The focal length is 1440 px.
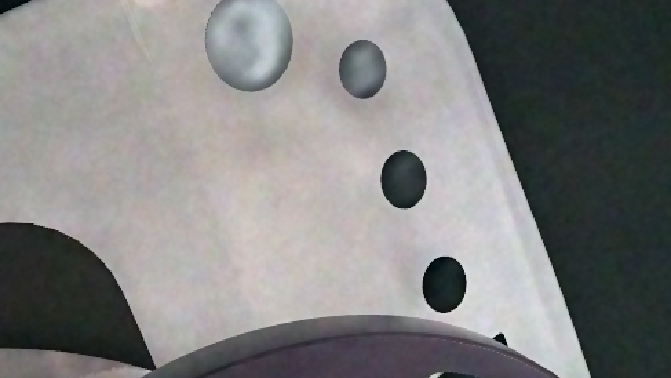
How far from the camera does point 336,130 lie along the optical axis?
173 millimetres

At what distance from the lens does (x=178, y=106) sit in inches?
6.34

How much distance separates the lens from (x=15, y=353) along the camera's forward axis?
0.472 feet

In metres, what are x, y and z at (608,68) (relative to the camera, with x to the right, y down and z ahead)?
(0.040, -0.018, 0.215)

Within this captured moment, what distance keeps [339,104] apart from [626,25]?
2.38 inches

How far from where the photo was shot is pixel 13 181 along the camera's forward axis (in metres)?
0.156

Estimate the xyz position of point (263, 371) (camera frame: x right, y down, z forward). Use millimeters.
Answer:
(-6, 15, 118)

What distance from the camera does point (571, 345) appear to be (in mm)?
197

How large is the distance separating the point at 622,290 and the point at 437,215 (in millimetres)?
52

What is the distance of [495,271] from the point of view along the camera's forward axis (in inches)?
7.43

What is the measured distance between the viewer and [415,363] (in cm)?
12.2

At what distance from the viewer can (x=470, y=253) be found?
0.186 meters

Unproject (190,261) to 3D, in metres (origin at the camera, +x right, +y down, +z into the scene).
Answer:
(-0.017, 0.008, 0.165)

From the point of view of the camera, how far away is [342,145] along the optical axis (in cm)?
17.4

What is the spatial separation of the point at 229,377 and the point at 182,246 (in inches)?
1.91
